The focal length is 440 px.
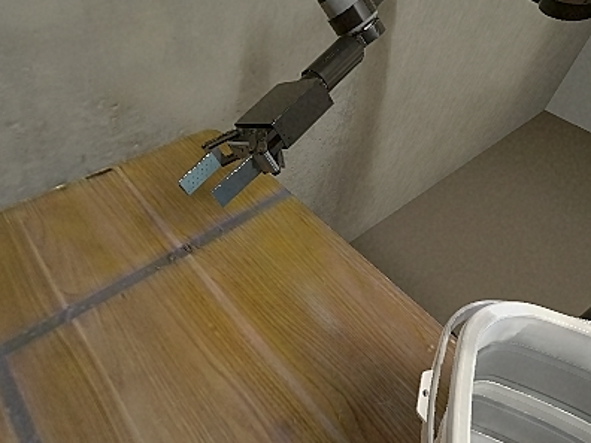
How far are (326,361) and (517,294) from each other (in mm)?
1522

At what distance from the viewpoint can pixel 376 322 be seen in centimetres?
63.7

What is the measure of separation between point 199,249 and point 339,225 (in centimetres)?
108.2

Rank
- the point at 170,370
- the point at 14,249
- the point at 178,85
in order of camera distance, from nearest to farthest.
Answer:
the point at 170,370 → the point at 14,249 → the point at 178,85

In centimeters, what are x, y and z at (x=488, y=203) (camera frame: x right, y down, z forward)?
(89.1, -9.8, 221.3)

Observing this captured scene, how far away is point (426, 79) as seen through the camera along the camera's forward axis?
143.3 centimetres

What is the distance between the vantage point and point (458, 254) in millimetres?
1960

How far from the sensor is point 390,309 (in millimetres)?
655

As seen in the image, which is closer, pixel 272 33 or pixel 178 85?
pixel 178 85

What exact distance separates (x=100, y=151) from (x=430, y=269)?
4.849 ft

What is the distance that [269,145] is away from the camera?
53.7cm

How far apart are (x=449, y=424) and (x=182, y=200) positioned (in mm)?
500

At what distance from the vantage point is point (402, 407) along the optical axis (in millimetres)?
568

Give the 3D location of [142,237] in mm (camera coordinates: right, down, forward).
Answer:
(-233, 24, 655)

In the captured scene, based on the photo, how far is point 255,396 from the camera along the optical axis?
0.541 m

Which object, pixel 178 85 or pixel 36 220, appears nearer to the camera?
pixel 36 220

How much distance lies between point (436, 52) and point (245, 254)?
102.7 centimetres

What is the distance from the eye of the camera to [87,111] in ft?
2.105

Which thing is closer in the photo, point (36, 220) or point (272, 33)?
point (36, 220)

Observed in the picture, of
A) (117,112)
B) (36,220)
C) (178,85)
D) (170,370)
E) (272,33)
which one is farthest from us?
(272,33)

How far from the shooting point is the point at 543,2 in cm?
71.6

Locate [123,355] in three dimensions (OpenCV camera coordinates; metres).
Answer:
(-0.210, 0.160, 0.538)

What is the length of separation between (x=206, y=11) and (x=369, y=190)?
1.107 meters
